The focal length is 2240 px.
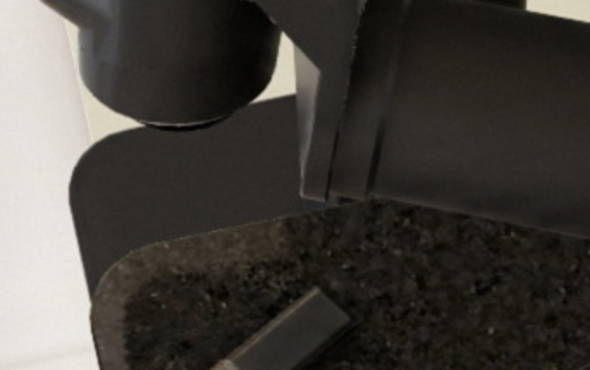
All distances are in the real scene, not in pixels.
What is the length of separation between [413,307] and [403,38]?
0.478 m

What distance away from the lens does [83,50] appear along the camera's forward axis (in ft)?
2.742

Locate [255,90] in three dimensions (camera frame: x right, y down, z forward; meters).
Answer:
(-0.015, -0.035, 0.837)

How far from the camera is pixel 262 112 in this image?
220.3 cm

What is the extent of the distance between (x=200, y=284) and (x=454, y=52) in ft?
1.636

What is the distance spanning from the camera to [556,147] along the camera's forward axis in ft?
2.486

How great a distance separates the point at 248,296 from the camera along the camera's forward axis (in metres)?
1.232

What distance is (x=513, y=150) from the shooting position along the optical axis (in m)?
0.759

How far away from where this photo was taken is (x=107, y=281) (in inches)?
48.87

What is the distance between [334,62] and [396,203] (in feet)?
1.737

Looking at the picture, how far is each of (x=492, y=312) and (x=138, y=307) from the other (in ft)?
0.636

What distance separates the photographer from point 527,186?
2.512ft

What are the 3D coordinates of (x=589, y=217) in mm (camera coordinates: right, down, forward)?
(101, 11, 771)

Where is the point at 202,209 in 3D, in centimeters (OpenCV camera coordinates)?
(-8.9, 2.3, 214.3)

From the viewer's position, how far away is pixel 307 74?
6.088 ft

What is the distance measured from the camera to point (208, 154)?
2.178m

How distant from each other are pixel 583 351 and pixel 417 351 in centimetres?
8.9
